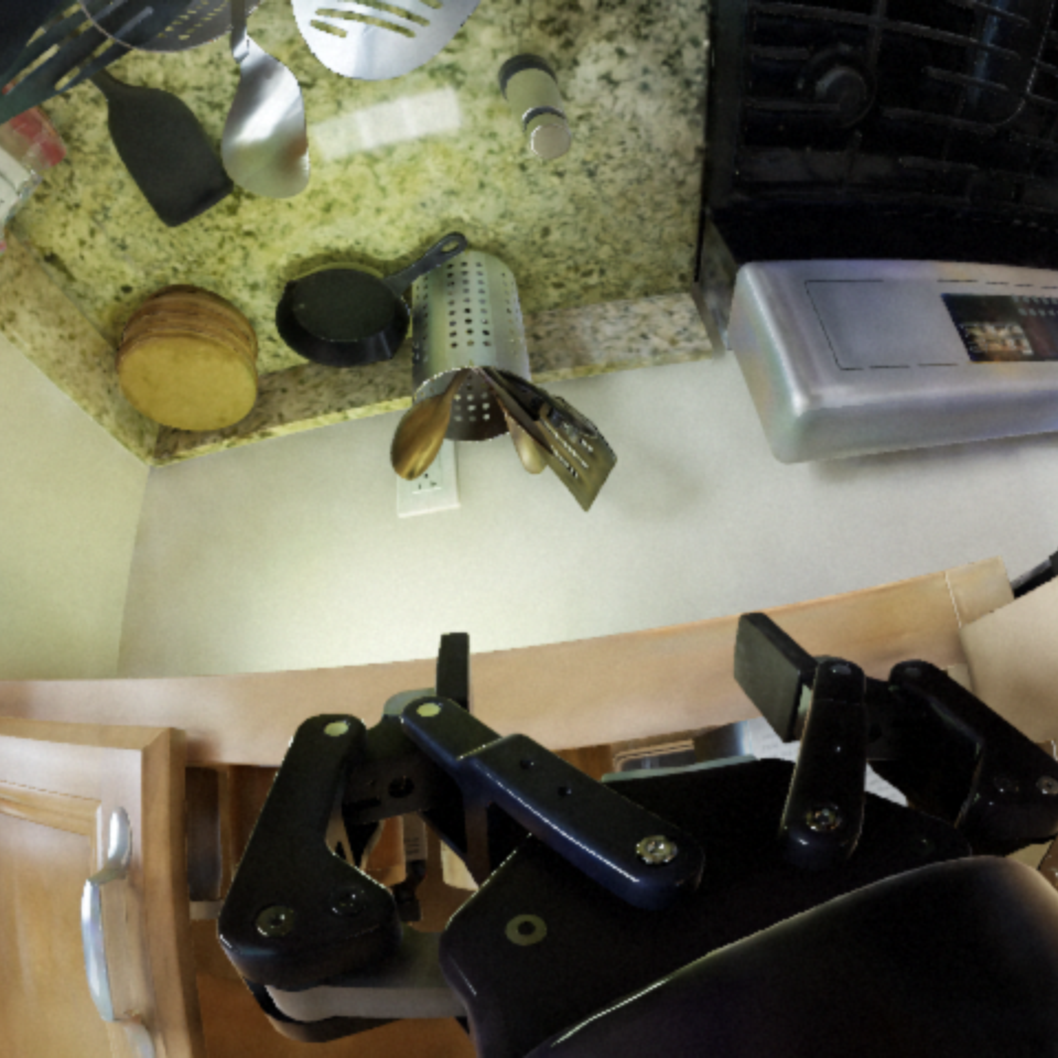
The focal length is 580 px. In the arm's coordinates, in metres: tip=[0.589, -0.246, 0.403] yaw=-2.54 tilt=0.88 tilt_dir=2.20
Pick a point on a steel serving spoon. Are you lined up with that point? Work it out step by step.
Steel serving spoon: pixel (272, 128)
Spot straight below the gripper: (485, 54)
Offset right in the picture ≈ -0.122 m
Offset up in the picture ≈ 0.050 m, ignoring height (the point only appears below the landing spot because of the viewpoint)
Picture right, in the arm's axes = (cos(yaw), sin(yaw)) = (cos(-2.54), sin(-2.54)) = (-0.824, -0.566)
Picture up, in the arm's axes = (-sin(yaw), cos(yaw)) = (0.566, -0.824)
Move = offset right × picture right + offset up × picture up = -0.122 × (-0.824, -0.566) + 0.050 × (0.566, -0.824) = (0.129, 0.028) m
New position = tip + move = (0.589, -0.246) + (0.129, 0.028) = (0.718, -0.218) m
Length of the move = √(0.129² + 0.028²) = 0.132 m
Lined up (within 0.02 m)? 0.132 ≥ 0.02, so no
